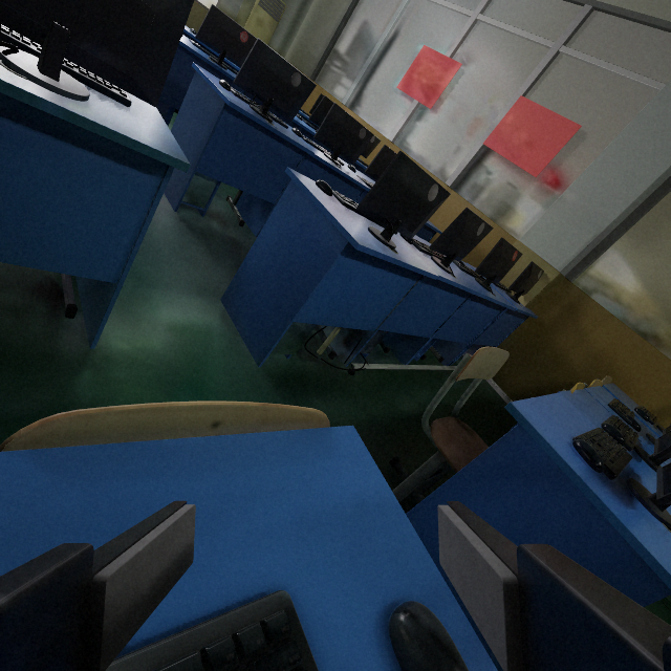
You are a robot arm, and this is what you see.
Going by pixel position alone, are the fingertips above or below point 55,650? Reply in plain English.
In the photo, the fingertips are above point 55,650.
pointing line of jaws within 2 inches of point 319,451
Yes.
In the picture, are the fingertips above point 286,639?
Yes.
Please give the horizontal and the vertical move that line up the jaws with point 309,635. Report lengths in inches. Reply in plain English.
Shift 0.6 inches to the left and 6.3 inches down.
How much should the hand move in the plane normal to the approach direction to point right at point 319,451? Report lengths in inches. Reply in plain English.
Aligning the claw with point 319,451 in gripper coordinates takes 0.6 inches to the left and 1.4 inches down.
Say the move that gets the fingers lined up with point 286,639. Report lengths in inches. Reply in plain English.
Roughly 1.2 inches to the left and 5.7 inches down.
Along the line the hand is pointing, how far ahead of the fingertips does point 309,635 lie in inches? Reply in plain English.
Point 309,635 is 8.9 inches ahead.
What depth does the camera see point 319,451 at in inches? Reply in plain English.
It's roughly 19.5 inches from the lens.
